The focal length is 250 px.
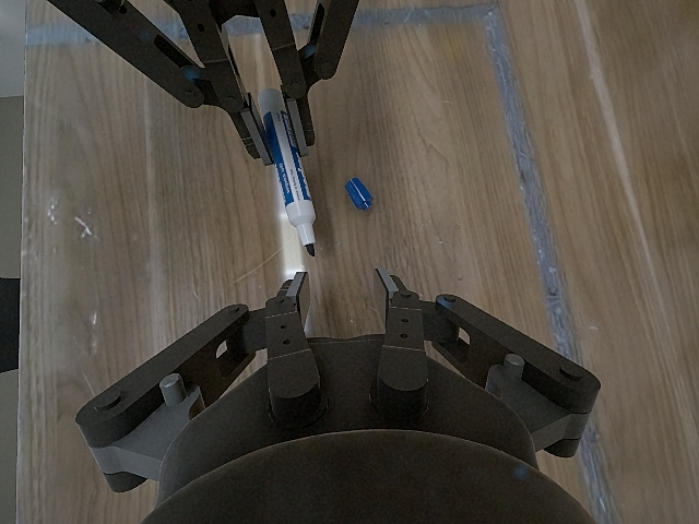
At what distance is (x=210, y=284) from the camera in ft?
0.715

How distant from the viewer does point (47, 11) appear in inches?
9.50

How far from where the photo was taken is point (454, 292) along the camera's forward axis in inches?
8.87

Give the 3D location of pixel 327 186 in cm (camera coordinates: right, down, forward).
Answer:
(-2.1, -7.1, 23.2)

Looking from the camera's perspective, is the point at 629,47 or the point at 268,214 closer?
the point at 268,214

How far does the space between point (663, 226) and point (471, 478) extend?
1.205ft

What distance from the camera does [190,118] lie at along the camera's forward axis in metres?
0.235

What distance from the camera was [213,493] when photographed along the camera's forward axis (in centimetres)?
2.5

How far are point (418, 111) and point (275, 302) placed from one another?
0.774 ft

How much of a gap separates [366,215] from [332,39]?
130 mm

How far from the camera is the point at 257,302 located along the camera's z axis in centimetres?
21.8

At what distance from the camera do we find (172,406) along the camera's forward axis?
0.231ft

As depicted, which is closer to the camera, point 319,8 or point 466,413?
point 466,413

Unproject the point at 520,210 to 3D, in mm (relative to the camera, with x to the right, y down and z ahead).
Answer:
(163, -50, 236)

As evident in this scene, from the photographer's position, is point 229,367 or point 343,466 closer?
point 343,466

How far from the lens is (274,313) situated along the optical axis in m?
0.103

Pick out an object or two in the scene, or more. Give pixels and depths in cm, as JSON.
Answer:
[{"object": "blue pen cap", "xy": [356, 193], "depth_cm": 21.5}]

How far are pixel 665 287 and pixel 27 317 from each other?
22.45 inches
